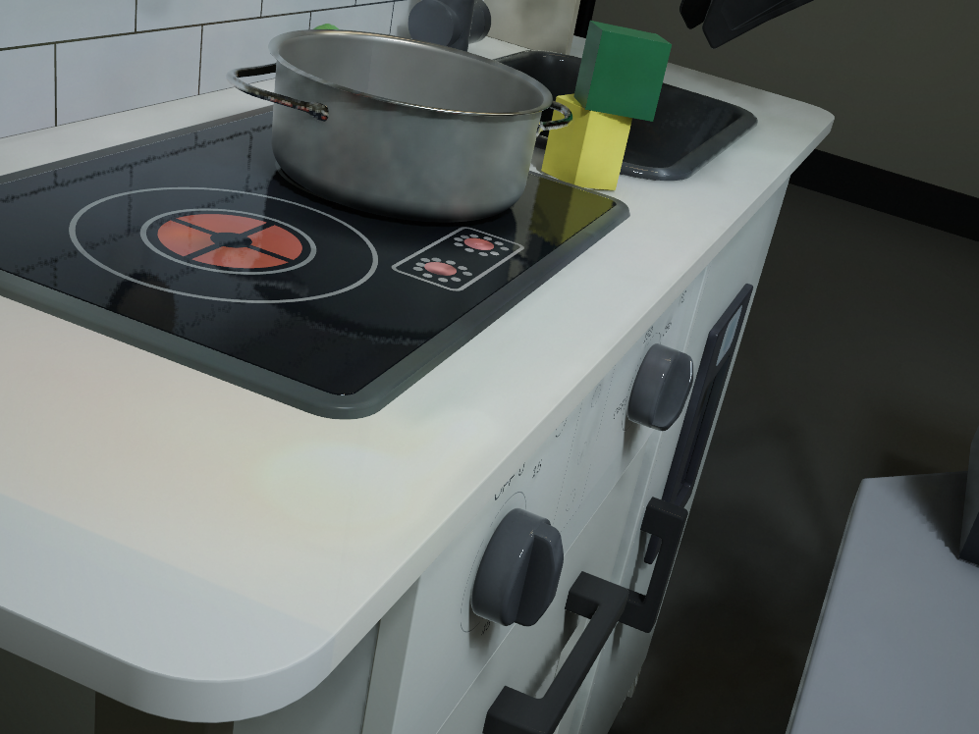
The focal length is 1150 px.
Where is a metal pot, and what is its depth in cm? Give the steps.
Position in the image: (463, 128)
Endpoints: (246, 93), (532, 157)
Size in the image = sqrt((532 - 246)**2 + (157 - 93)**2) = 293 px
Actual size ~ 11.8 cm
Distance from the camera = focal length * actual size / size in the image = 1150 * 11.8 / 293 = 46.3 cm
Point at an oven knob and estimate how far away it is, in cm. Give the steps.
Position in the image: (661, 366)
Endpoints: (646, 426), (675, 349)
Size in the image = sqrt((675 - 646)**2 + (426 - 349)**2) = 82 px
Actual size ~ 3.9 cm
Distance from the camera = focal length * actual size / size in the image = 1150 * 3.9 / 82 = 54.7 cm
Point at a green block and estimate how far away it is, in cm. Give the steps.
Position in the image: (623, 53)
Endpoints: (613, 114), (631, 28)
Size in the image = sqrt((631 - 613)**2 + (114 - 28)**2) = 88 px
Actual size ~ 4.4 cm
Distance from the camera = focal length * actual size / size in the image = 1150 * 4.4 / 88 = 57.5 cm
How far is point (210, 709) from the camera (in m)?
0.24
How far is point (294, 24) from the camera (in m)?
0.64
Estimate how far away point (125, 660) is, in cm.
23.4
